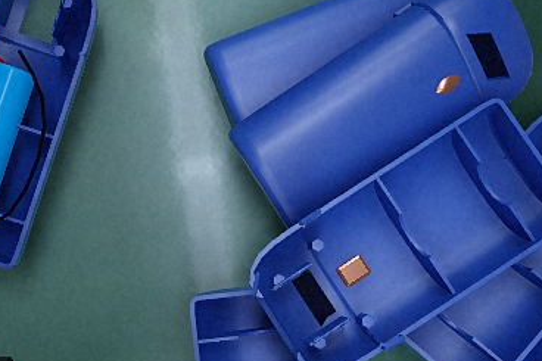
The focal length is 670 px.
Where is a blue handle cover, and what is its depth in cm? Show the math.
Pixel: (363, 255)
Edges: (278, 330), (540, 155)
Size in pixels = √((540 − 278)² + (330 − 155)²) = 315 px
Actual size ≈ 9.2 cm
Distance from the camera = focal length × actual size / size in pixels = 670 × 9.2 / 315 = 19.6 cm
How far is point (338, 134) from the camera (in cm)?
19.7
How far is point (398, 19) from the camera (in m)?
0.201
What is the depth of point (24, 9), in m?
0.221
